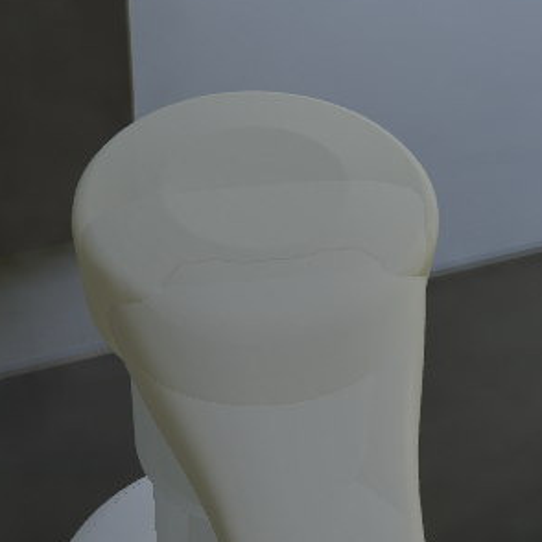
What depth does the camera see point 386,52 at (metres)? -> About 0.260 m
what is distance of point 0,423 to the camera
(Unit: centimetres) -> About 21.0 cm
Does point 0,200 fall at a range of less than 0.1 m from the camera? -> No
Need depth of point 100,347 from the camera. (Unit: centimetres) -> About 20.8 cm
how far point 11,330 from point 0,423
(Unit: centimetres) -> About 1.4 cm
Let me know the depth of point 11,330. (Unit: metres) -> About 0.209 m
